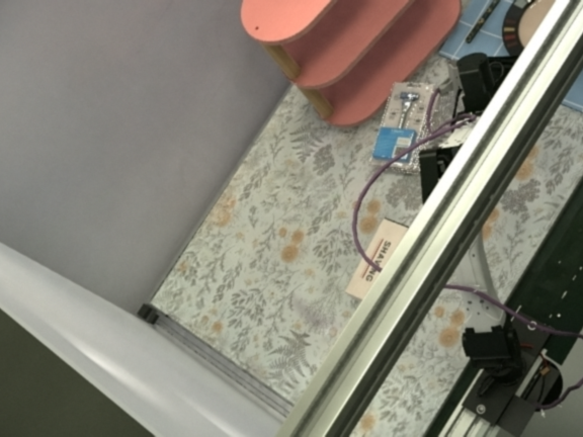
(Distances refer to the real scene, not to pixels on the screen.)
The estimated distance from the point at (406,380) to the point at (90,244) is 0.7 metres.
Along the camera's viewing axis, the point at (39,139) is 1.8 metres out.
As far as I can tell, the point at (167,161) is 2.1 metres from the camera.
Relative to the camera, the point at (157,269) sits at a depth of 2.2 metres.
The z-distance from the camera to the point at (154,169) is 2.1 metres.
